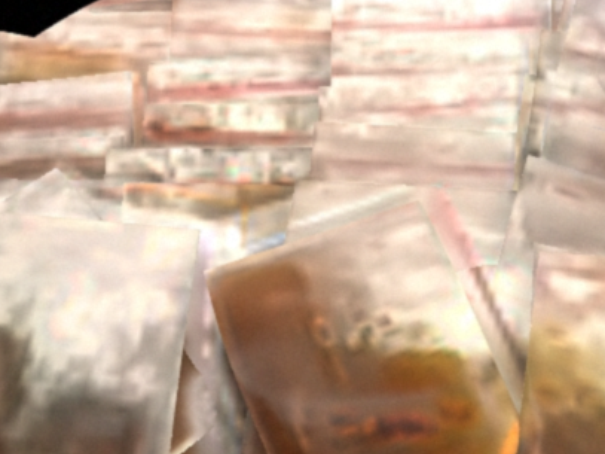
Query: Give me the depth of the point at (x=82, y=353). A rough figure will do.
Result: About 25cm.
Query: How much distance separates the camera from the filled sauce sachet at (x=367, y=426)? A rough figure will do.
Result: The depth is 24cm.
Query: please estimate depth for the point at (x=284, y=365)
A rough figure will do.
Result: Depth: 25cm.
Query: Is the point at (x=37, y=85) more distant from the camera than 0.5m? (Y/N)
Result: N.
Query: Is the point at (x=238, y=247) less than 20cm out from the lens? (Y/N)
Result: N.
